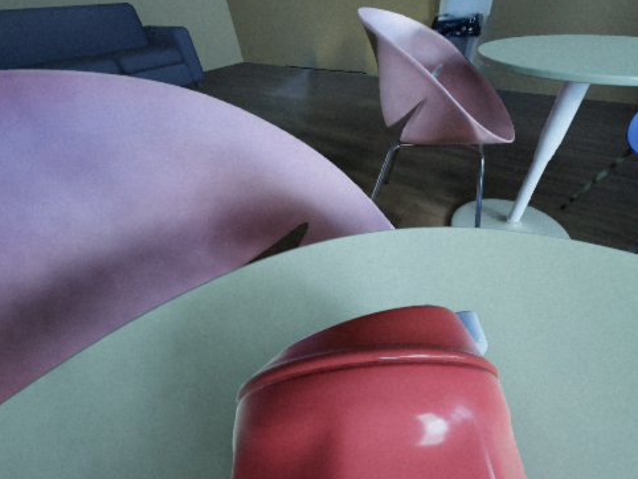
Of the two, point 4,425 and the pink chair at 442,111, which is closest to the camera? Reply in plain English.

Point 4,425 sits closer.

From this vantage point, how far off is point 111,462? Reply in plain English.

Looks like 13.6 cm.

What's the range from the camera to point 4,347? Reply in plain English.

38.6 cm from the camera.

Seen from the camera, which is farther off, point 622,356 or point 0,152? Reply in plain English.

Point 0,152, it's more distant.

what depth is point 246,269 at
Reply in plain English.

Estimated at 20.9 cm.

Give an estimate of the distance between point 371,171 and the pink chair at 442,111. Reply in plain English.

Looks like 89.7 cm.

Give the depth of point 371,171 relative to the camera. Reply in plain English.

Roughly 160.4 cm.

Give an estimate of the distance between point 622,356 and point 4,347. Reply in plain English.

That's roughly 59.6 cm.

